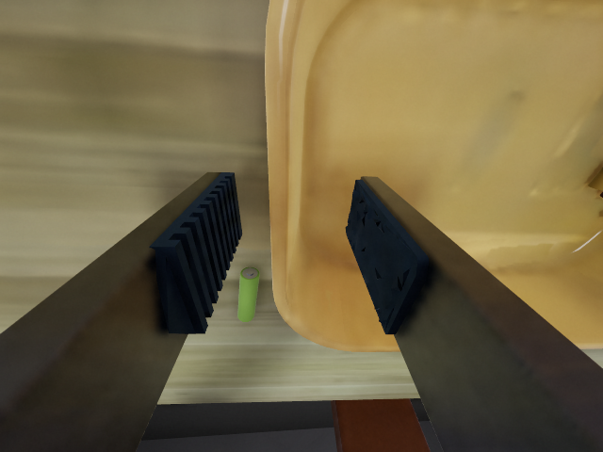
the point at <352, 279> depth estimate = 14.6 cm
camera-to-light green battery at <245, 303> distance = 16.1 cm
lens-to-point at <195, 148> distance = 11.4 cm
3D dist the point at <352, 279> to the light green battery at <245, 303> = 8.4 cm
